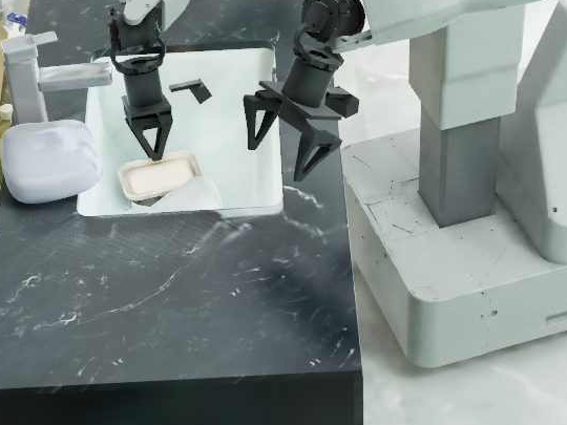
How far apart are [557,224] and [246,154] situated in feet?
2.287

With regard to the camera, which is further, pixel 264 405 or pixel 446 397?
pixel 446 397

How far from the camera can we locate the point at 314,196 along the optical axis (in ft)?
7.177

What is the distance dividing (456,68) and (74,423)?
3.572 ft

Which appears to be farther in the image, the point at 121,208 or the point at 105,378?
the point at 121,208

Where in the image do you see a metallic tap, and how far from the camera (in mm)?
(21, 50), 2190 mm

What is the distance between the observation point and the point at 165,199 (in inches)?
92.69

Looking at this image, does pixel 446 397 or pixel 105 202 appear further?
pixel 446 397

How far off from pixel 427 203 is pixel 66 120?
1.033 metres

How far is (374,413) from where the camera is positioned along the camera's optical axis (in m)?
3.012

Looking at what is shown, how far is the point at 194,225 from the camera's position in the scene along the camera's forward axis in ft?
7.064

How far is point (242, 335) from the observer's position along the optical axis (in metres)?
1.991

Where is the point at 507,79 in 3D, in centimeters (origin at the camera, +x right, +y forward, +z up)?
(41.4, 280.3, 24.6)

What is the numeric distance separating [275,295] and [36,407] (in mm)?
350

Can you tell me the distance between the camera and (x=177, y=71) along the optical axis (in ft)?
8.206

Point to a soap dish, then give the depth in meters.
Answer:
(134,186), 2.415 meters

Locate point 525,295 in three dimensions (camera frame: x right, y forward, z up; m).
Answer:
(0.470, 2.952, -0.161)

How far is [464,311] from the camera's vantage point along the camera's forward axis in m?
2.925

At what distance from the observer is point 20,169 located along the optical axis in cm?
216.4
